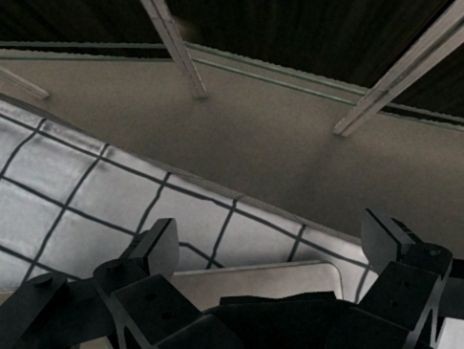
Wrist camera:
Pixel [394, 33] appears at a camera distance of 45 centimetres.
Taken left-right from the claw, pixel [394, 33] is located 19 centimetres right.
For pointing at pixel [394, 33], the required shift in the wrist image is up.
